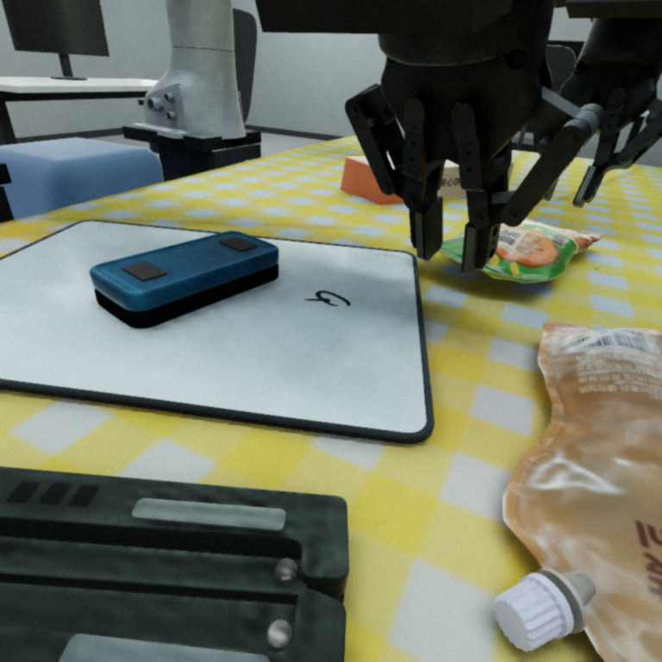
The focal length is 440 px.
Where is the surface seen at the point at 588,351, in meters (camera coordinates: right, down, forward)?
(0.129, 0.010, 0.219)

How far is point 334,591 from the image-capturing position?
0.123m

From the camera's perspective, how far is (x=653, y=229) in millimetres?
503

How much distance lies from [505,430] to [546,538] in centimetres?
6.1

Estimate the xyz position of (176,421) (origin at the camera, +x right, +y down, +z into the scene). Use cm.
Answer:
(-6.8, 4.0, 19.1)

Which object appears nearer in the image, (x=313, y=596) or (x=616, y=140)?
(x=313, y=596)

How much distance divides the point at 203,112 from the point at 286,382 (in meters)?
0.733

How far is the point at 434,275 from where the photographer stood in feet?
1.145

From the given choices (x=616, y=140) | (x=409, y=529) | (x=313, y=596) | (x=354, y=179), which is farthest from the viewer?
(x=354, y=179)

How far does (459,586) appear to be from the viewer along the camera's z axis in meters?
0.136

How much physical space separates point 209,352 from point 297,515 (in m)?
0.118

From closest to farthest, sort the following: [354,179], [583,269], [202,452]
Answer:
[202,452], [583,269], [354,179]

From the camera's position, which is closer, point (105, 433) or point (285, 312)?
point (105, 433)

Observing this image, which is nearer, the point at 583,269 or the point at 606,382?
the point at 606,382

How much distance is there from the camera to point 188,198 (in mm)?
500

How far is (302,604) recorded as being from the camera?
0.370 feet

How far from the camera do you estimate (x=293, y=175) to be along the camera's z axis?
641mm

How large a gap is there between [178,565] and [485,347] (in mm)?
199

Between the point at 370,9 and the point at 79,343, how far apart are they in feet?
0.664

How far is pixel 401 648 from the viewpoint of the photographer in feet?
0.396

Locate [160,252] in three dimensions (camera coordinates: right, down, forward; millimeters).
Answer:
(-112, -51, 285)

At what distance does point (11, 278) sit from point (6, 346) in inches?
3.58

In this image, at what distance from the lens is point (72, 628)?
10.8 centimetres
